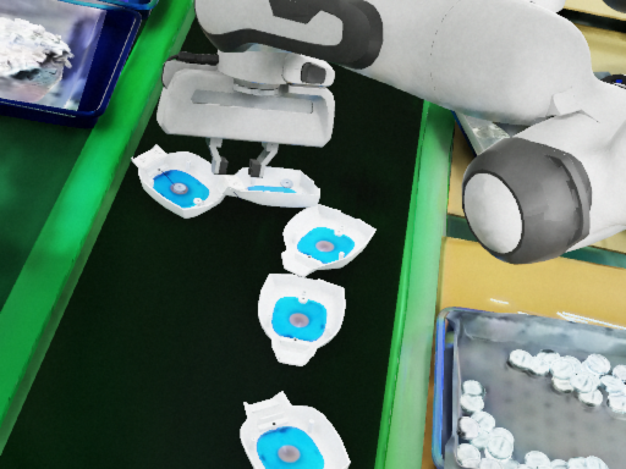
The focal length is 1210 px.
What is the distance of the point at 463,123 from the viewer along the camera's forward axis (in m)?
1.549

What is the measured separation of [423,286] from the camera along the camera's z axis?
4.462 feet

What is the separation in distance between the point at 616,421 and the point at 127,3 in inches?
34.78

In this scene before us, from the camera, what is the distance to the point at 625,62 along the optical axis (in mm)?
1793

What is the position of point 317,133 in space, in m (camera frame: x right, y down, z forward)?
(0.005, -0.117, 1.393)

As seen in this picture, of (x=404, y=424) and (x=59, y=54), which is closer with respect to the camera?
(x=404, y=424)

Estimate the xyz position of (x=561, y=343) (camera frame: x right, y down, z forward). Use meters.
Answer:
(0.268, 0.118, 1.299)

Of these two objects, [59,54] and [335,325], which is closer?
[335,325]

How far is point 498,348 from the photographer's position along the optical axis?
129.0cm

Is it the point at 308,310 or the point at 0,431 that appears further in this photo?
the point at 308,310

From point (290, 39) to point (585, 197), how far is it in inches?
13.59

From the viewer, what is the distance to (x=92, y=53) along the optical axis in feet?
5.181

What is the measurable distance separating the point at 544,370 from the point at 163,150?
527 millimetres

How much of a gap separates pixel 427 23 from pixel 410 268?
0.407 metres

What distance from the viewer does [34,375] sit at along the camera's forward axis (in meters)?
1.192

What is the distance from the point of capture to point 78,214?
4.479 feet

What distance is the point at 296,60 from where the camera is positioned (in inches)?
52.46
